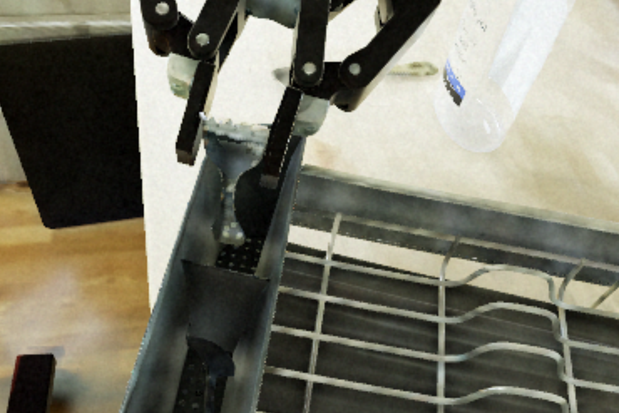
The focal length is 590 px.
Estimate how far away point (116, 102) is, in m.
1.337
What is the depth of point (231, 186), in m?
0.268
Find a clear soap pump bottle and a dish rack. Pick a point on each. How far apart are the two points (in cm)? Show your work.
Clear soap pump bottle: pixel (499, 35), depth ≈ 49.7 cm
Dish rack: pixel (616, 251), depth ≈ 41.5 cm
Offset across the image ≈ 19.2 cm
Depth offset = 49.7 - 41.5 = 8.2 cm
Distance = √(offset across the image² + depth offset²) = √(19.2² + 8.2²) = 20.9 cm
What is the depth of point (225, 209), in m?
0.298
